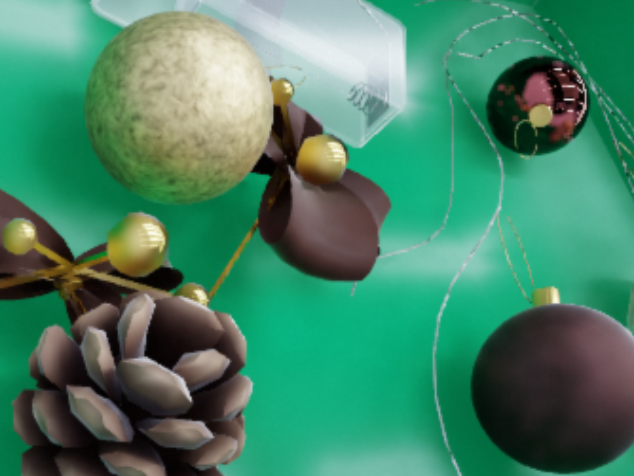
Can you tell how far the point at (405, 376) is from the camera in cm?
22
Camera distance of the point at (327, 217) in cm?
18
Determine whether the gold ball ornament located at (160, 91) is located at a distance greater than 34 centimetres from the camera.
no
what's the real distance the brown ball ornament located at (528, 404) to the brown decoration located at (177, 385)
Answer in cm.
11
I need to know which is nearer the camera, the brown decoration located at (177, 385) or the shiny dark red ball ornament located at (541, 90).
brown decoration
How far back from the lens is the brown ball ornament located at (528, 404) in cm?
21
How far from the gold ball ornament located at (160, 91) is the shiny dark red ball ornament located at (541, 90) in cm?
15
